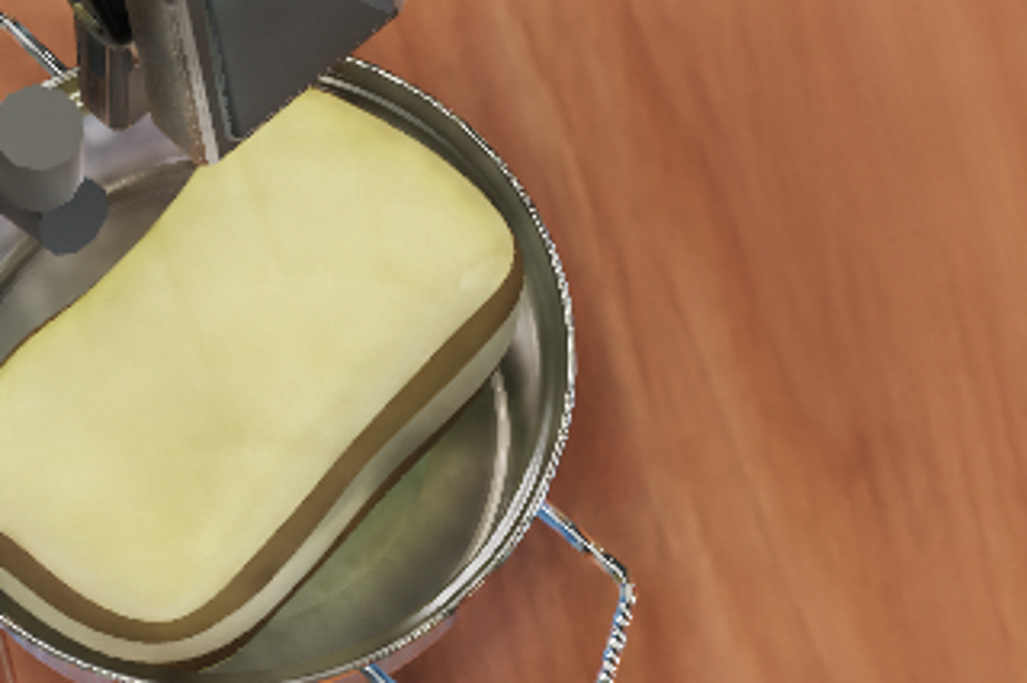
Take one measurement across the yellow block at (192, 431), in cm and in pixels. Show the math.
Physical span ≈ 8.6 cm
Edges: (19, 605), (455, 170)
Apparent span = √((455 - 19)² + (605 - 170)²) = 616 px
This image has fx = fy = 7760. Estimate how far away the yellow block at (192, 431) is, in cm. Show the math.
Distance from the camera = focal length × physical span / apparent span = 7760 × 8.6 / 616 = 108.3 cm
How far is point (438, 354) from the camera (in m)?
1.08
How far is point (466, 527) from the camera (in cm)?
111.9
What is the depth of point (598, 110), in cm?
113.9
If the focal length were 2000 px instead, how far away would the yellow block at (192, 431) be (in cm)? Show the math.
Distance from the camera = focal length × physical span / apparent span = 2000 × 8.6 / 616 = 27.9 cm
